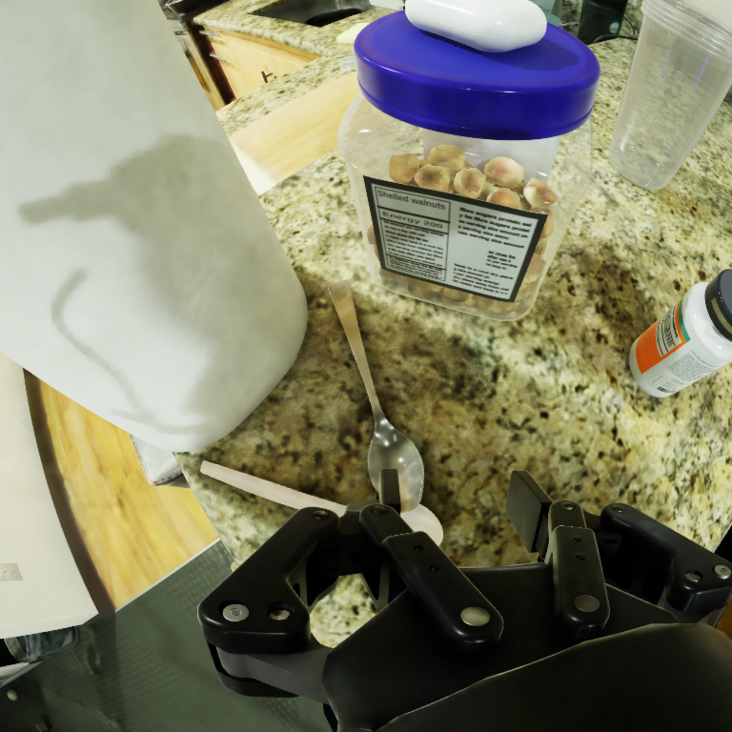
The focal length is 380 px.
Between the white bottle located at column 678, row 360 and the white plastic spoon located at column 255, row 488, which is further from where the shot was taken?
It would be the white plastic spoon.
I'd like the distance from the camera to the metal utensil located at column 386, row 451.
23.6 cm, roughly.
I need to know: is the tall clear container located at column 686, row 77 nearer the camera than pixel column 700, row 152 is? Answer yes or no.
yes
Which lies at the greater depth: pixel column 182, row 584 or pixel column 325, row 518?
Probably pixel column 182, row 584.
